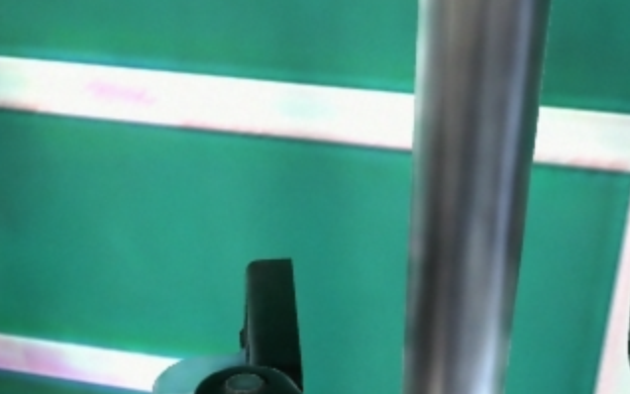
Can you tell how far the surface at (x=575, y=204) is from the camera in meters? 0.232 m
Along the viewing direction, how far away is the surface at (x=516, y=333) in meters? 0.256 m
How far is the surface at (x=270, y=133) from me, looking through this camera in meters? 0.238 m
